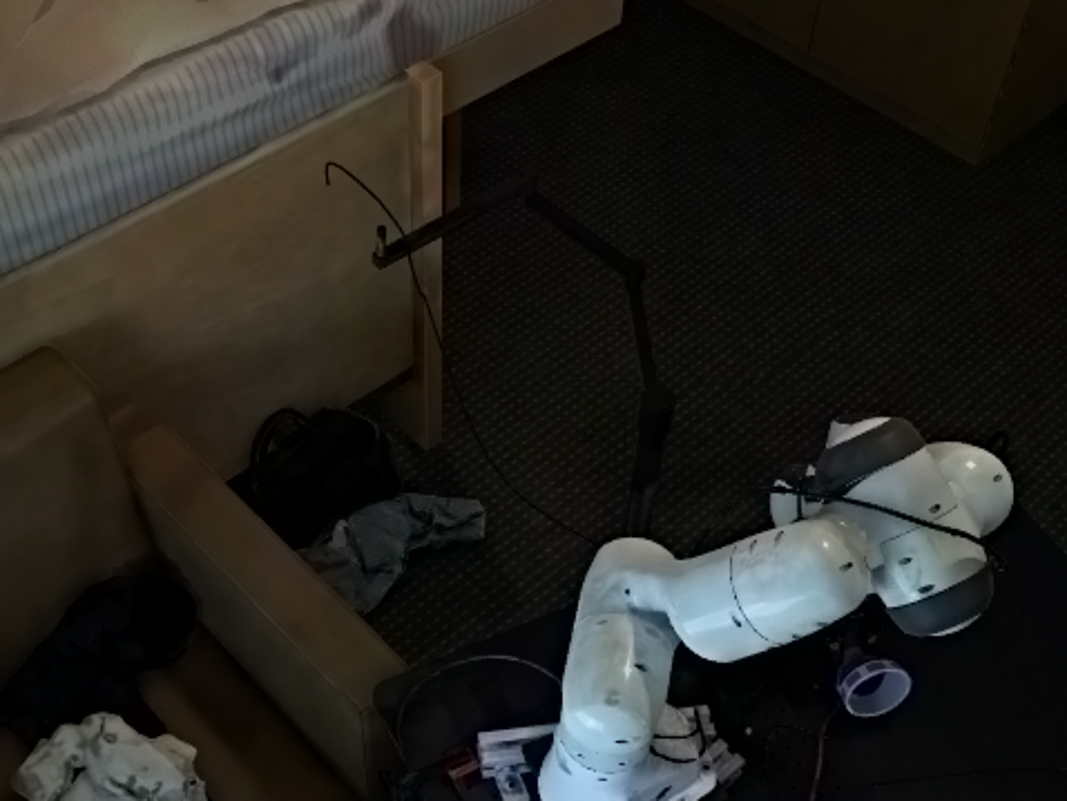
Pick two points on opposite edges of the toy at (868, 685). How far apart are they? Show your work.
True size ≈ 8.9 cm
Endpoints: (839, 667), (899, 704)
Size in the image = √((899 − 839)² + (704 − 667)²) = 70 px
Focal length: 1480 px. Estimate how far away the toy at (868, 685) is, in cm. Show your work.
Distance from the camera = focal length × true size ÷ size in the image = 1480 × 8.9 ÷ 70 = 188.2 cm
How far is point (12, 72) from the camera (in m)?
2.112
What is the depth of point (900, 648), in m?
2.064
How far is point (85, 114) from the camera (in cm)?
212.3
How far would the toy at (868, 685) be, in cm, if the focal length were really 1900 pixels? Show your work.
Distance from the camera = focal length × true size ÷ size in the image = 1900 × 8.9 ÷ 70 = 241.6 cm
